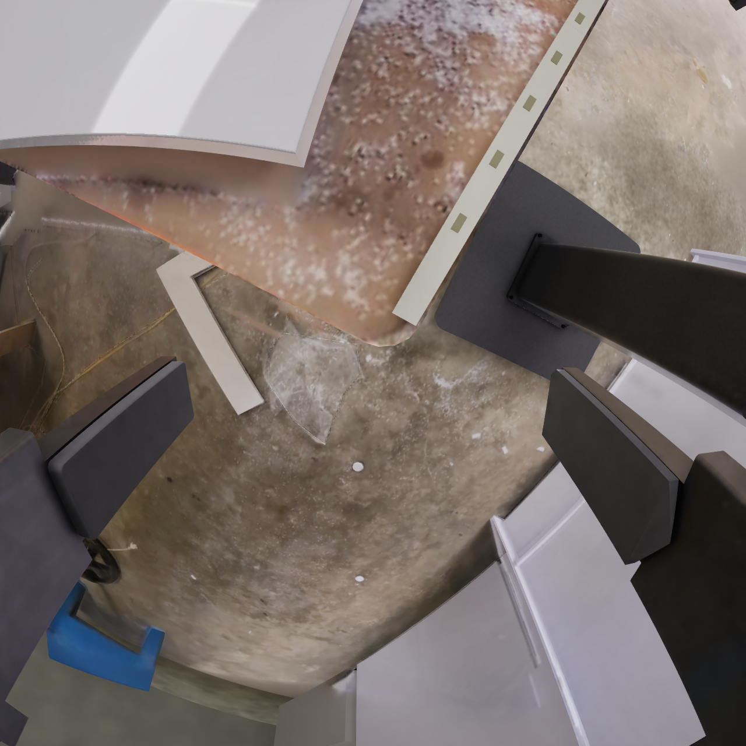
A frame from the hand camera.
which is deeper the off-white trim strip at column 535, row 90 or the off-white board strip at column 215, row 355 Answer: The off-white board strip
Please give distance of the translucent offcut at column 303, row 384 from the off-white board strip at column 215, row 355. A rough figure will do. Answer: 10 inches
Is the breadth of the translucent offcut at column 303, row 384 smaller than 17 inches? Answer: Yep
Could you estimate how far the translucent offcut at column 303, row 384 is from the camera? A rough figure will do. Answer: 40 inches
